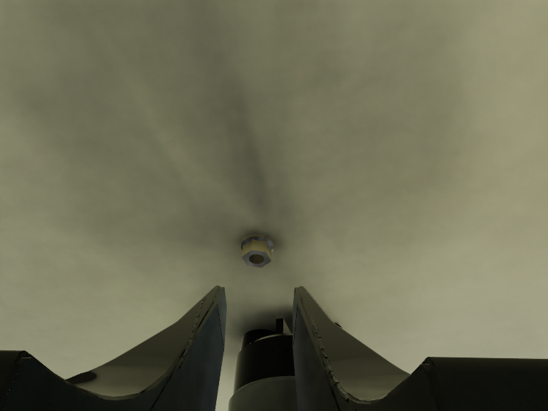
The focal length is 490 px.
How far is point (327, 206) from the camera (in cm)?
15.3
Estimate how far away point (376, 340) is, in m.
0.212
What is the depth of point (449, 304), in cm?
19.1
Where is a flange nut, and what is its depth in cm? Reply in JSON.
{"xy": [262, 247], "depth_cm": 16.1}
